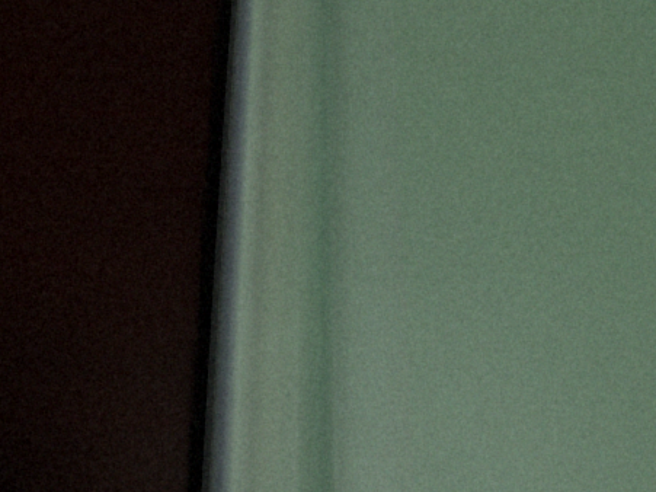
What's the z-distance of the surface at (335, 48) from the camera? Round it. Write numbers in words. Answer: fourteen centimetres
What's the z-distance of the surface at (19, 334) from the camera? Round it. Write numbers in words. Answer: thirteen centimetres
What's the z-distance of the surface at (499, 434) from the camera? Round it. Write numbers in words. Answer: twelve centimetres
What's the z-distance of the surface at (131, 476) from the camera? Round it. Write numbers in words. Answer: twelve centimetres
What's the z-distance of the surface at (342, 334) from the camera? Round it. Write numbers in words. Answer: twelve centimetres
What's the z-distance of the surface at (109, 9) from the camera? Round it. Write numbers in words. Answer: sixteen centimetres
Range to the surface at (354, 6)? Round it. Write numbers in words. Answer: fifteen centimetres
